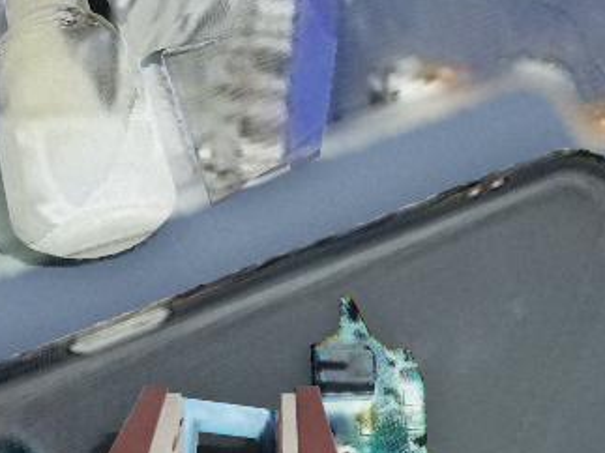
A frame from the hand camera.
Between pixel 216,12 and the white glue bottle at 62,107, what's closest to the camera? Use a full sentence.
In the depth comparison of pixel 216,12 and the white glue bottle at 62,107, the closer one is the white glue bottle at 62,107.
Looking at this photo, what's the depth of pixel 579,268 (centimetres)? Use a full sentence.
The camera is separated from pixel 579,268 by 20.9 centimetres.
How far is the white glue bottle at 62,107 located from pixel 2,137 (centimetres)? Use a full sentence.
Taking depth into account, the white glue bottle at 62,107 and pixel 2,137 are 1.5 centimetres apart.
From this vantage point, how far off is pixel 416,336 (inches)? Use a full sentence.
Looking through the camera, pixel 416,336 is about 7.9 inches away.
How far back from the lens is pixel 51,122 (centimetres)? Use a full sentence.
Relative to the camera, pixel 51,122 sits at a depth of 20.2 centimetres.
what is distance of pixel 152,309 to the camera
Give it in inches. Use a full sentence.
The distance from the camera to pixel 152,309 is 7.6 inches.
